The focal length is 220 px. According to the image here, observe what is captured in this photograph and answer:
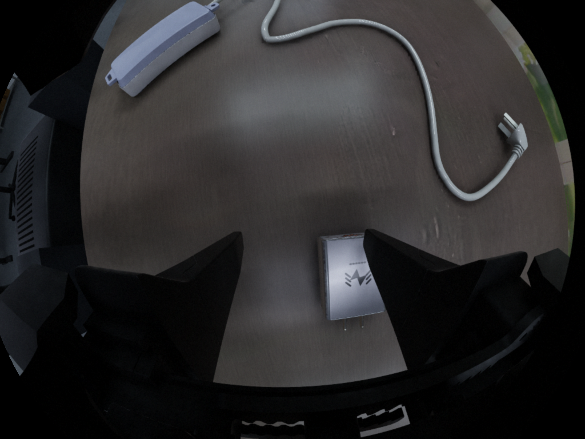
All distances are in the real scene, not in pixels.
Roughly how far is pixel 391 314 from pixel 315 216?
0.086m

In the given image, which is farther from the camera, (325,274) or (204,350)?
(325,274)

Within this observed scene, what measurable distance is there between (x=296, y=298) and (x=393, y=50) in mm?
249

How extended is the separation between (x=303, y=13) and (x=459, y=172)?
22.4 centimetres

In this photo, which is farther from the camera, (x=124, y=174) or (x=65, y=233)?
(x=65, y=233)

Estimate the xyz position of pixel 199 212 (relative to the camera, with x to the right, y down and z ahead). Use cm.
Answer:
(-6.9, -0.5, 15.0)

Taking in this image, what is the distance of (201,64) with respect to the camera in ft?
0.499

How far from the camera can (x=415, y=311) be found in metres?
0.066

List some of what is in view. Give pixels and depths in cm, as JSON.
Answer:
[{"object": "power strip cord", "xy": [399, 36], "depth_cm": 14.9}]

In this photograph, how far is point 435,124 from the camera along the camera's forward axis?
0.483 feet

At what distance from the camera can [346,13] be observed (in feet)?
0.510

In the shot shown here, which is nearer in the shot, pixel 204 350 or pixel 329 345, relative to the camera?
pixel 204 350

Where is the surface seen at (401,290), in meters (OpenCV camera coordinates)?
(0.043, 0.028, 0.075)

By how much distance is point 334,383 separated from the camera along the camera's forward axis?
5.90 inches

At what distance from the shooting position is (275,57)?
6.03 inches

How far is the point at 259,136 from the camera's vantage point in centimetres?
15.2

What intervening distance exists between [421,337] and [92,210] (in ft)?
0.861

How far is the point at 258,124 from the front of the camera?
0.499ft
